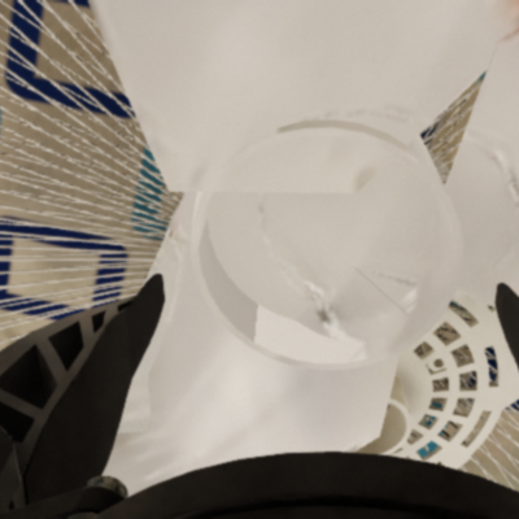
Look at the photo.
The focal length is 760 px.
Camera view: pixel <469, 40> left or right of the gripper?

right

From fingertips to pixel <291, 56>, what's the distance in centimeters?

~5.5 cm

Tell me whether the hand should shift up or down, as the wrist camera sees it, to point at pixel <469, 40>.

up

